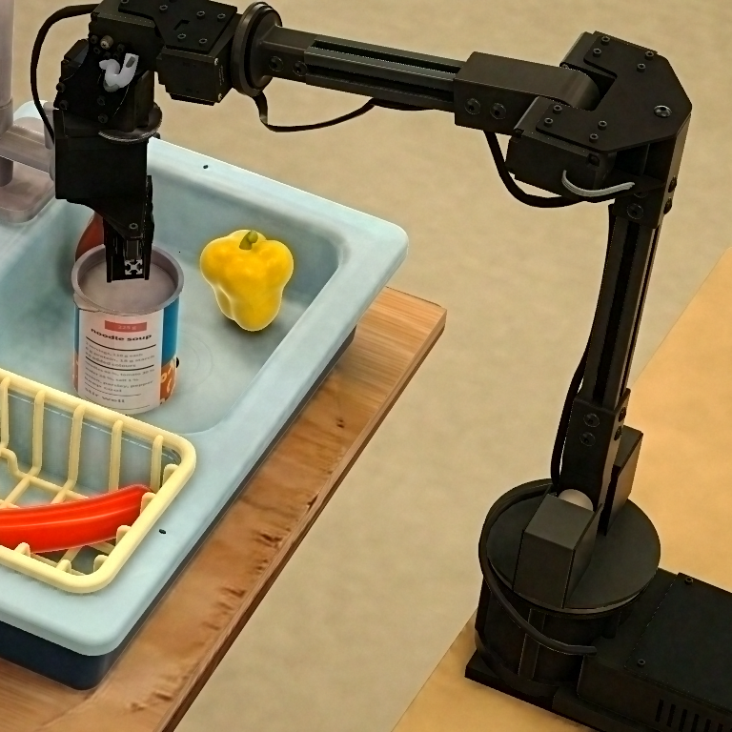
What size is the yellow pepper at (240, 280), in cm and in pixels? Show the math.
True size ≈ 5.5 cm
Edge pixels: (225, 315), (261, 234)
Size in the image = √((261 − 225)² + (315 − 234)²) = 89 px
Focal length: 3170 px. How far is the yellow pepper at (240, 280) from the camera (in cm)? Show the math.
Depth = focal length × true size / size in the image = 3170 × 5.5 / 89 = 195.9 cm
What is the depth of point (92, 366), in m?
1.86
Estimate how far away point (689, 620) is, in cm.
178.7
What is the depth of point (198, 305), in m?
1.96
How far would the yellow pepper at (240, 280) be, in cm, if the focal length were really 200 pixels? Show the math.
Depth = focal length × true size / size in the image = 200 × 5.5 / 89 = 12.4 cm
